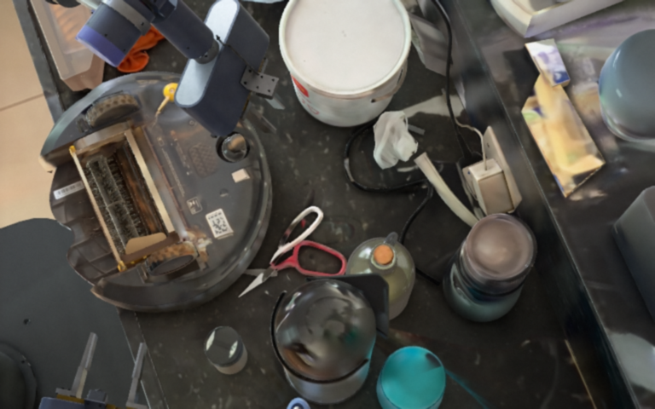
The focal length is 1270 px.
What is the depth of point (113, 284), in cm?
178.3
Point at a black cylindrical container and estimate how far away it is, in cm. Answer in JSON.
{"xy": [475, 279], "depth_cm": 167.5}
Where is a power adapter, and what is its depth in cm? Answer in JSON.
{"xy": [499, 198], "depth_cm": 177.8}
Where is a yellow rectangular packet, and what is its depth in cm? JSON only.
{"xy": [570, 134], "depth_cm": 167.4}
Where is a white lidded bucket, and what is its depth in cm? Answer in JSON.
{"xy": [377, 102], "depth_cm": 185.2}
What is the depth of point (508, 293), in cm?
170.6
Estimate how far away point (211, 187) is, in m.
1.818
